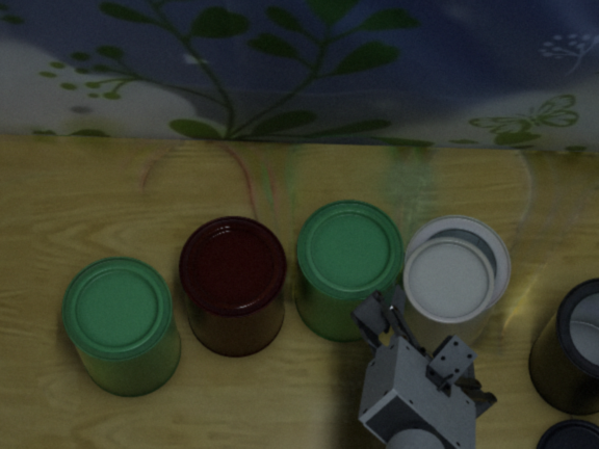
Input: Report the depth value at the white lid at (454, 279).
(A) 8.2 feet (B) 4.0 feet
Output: (B)
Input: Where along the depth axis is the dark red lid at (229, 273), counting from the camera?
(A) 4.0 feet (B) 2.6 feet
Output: (A)
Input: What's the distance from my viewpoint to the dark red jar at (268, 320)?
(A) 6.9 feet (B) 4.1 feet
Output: (B)
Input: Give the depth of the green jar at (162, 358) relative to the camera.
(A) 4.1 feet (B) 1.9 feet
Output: (A)
